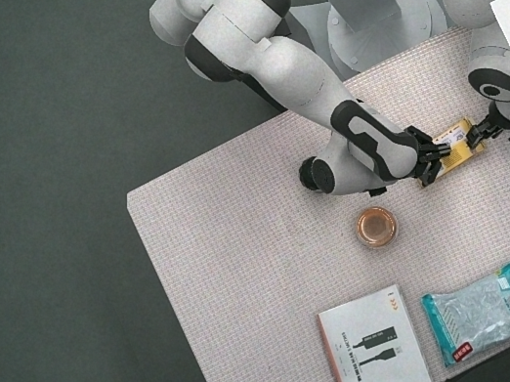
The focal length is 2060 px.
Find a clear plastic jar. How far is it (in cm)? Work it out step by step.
Pixel: (372, 223)
Edges: (354, 227), (398, 227)
Apparent size = 398 − 354 = 44 px
Real size ≈ 8.7 cm
Depth = focal length × real size ÷ apparent size = 2060 × 8.7 ÷ 44 = 407.3 cm
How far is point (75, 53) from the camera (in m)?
5.028
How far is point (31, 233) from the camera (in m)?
4.990
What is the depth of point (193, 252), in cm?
423.2
